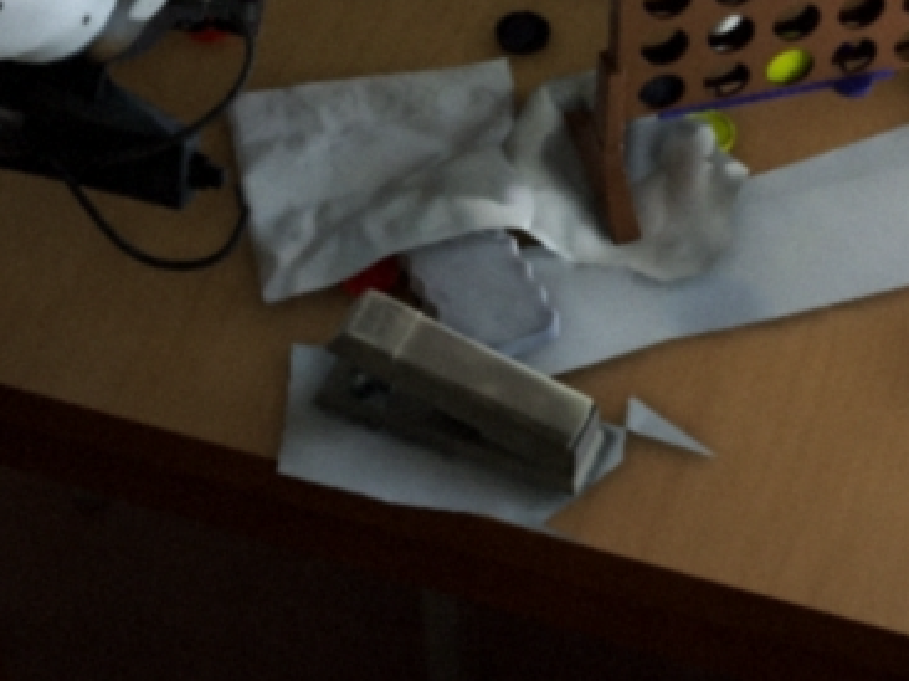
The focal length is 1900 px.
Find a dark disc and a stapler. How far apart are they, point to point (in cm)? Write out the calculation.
Dark disc: pixel (515, 28), depth ~ 110.1 cm
Stapler: pixel (468, 411), depth ~ 88.2 cm
Offset in the image plane ~ 20.4 cm
Depth offset = 110.1 - 88.2 = 21.9 cm
Total distance = sqrt(offset in the image plane**2 + depth offset**2) = sqrt(20.4**2 + 21.9**2) = 29.9 cm
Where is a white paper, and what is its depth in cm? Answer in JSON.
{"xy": [339, 207], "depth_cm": 100.9}
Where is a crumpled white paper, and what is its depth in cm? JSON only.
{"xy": [704, 175], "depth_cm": 99.8}
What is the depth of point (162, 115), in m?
0.932
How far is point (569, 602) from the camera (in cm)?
94.9
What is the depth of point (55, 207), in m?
1.024
